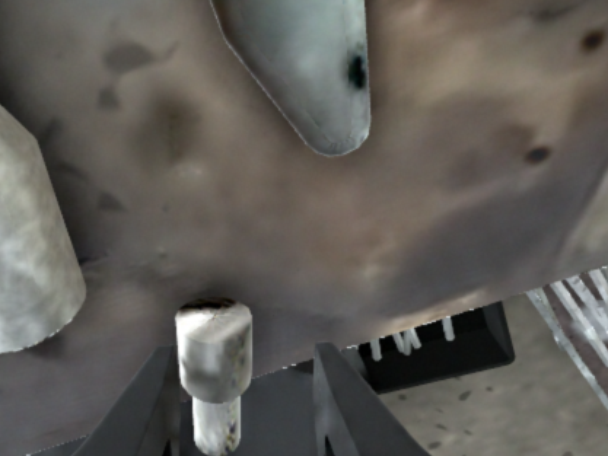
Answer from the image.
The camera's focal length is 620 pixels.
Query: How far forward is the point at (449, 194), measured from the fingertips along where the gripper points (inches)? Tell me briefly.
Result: About 0.6 in.
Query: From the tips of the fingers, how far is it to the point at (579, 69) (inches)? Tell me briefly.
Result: roughly 2.9 in
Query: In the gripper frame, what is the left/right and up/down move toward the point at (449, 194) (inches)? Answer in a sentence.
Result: Shift it 1.4 in to the right and 1.1 in up.
